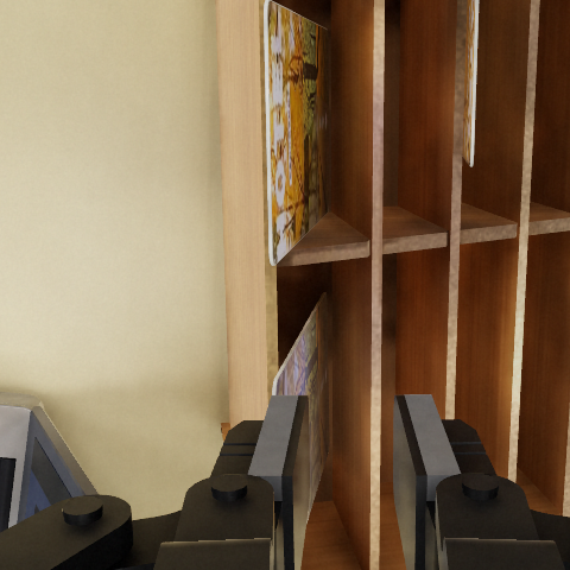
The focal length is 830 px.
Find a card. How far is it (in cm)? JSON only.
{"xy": [295, 173], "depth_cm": 19.6}
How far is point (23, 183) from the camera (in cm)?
30.9
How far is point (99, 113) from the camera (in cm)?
30.9
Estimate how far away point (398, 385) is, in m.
0.281
